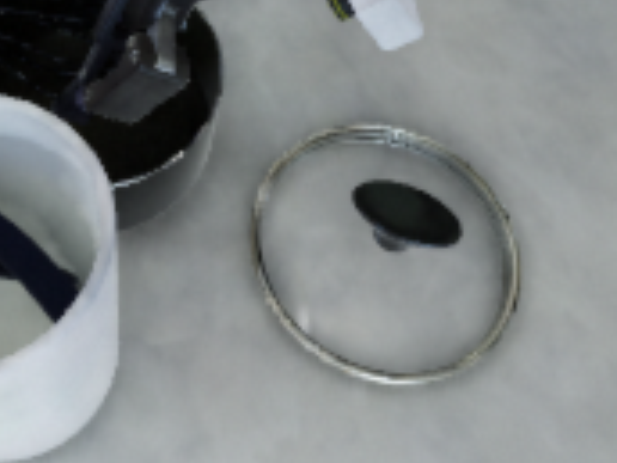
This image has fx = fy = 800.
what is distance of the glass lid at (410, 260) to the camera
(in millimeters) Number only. 495
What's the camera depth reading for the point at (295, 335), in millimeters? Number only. 478
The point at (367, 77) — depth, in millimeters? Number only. 579
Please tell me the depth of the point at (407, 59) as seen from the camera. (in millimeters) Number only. 592
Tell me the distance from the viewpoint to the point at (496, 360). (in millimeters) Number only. 514
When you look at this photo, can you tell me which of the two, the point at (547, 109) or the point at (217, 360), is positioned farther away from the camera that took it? point at (547, 109)
